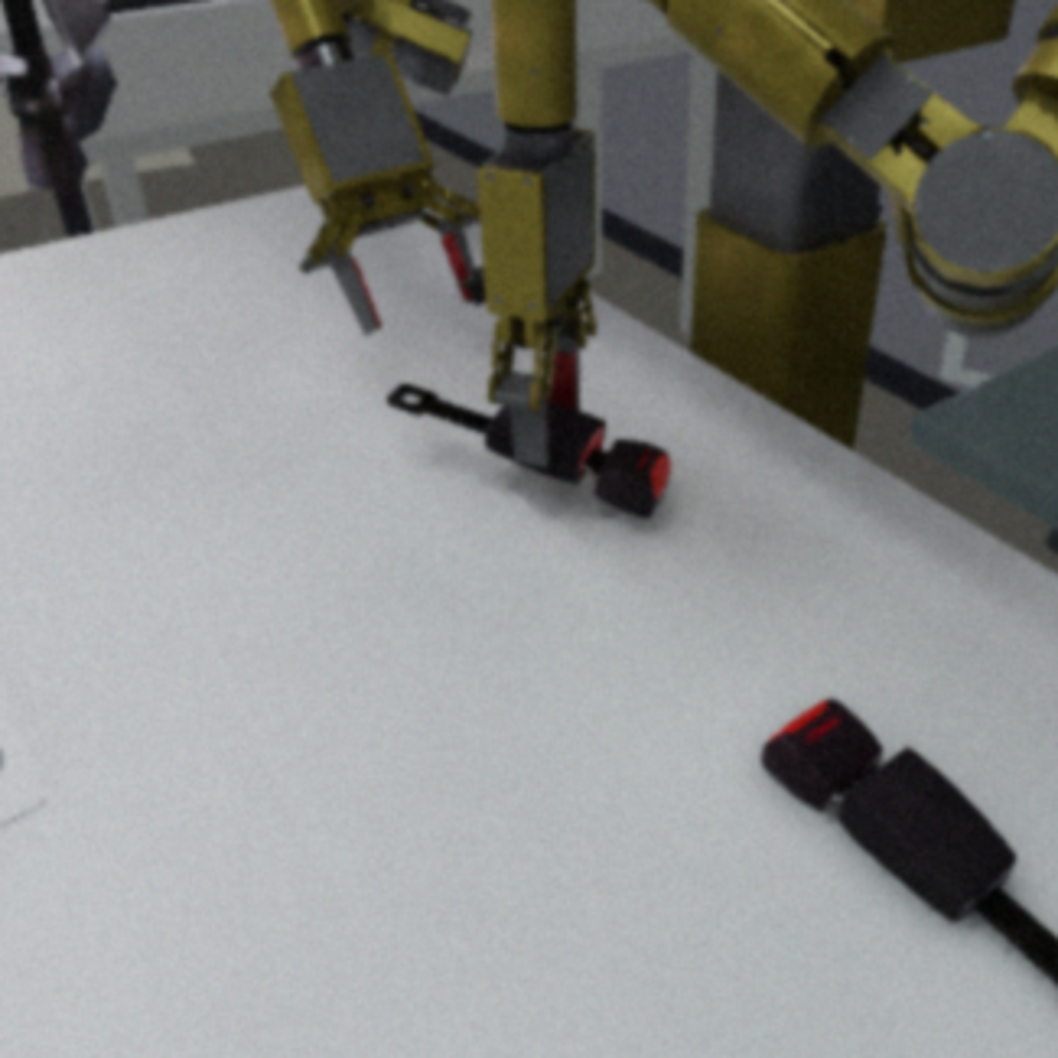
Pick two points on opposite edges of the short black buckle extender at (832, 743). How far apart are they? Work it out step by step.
Real size ≈ 5.5 cm
Endpoints: (786, 790), (858, 718)
Apparent size = √((858 - 786)² + (790 - 718)²) = 102 px
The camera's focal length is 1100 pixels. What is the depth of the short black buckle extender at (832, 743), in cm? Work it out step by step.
Depth = focal length × real size / apparent size = 1100 × 5.5 / 102 = 59.3 cm
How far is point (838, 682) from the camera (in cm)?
65.1
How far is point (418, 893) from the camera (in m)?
0.53
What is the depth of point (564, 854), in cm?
55.0
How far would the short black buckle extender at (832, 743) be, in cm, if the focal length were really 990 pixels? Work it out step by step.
Depth = focal length × real size / apparent size = 990 × 5.5 / 102 = 53.4 cm
